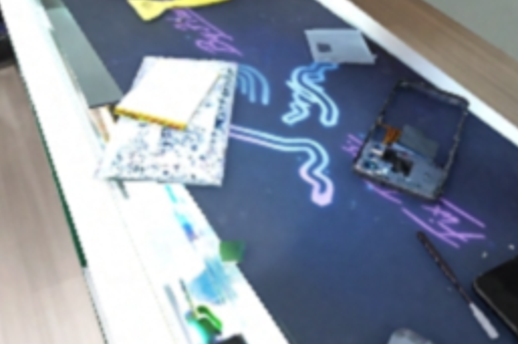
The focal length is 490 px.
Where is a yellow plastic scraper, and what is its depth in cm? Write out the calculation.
Position in the image: (146, 7)
Edge pixels: (135, 9), (227, 1)
Size in pixels = sqrt((227 - 135)^2 + (9 - 1)^2) = 92 px
True size: about 11.2 cm
Distance from the camera = focal length * true size / size in pixels = 490 * 11.2 / 92 = 59.7 cm
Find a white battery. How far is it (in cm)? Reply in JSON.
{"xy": [164, 105], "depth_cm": 42.5}
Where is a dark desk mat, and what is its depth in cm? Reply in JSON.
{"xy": [305, 274], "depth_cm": 33.0}
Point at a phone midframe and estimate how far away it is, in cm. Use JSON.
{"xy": [418, 178], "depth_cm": 40.7}
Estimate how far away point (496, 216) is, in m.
0.390
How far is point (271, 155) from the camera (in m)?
0.413
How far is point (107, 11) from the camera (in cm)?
56.3
